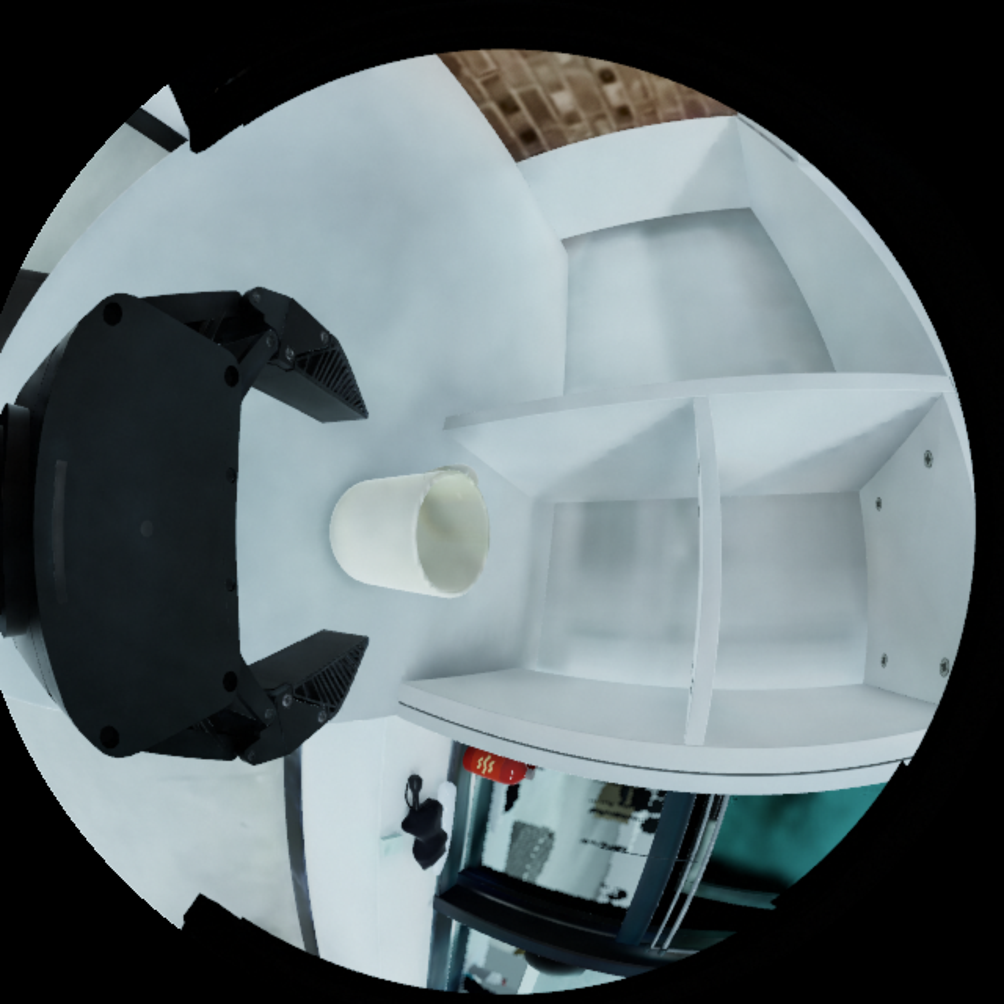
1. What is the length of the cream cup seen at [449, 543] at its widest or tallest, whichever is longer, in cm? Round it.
around 11 cm
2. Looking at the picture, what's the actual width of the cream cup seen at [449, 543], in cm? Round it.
around 8 cm
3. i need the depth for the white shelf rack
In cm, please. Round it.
around 35 cm
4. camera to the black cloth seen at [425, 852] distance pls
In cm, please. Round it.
around 64 cm
